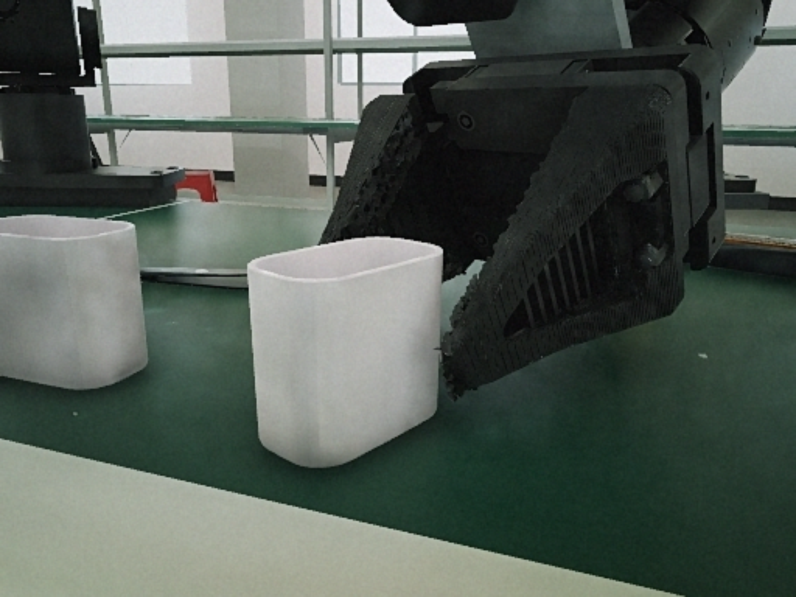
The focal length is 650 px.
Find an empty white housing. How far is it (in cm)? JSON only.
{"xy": [327, 314], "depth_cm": 13.1}
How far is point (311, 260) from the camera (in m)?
0.158
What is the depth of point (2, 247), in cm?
17.2
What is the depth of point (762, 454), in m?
0.150
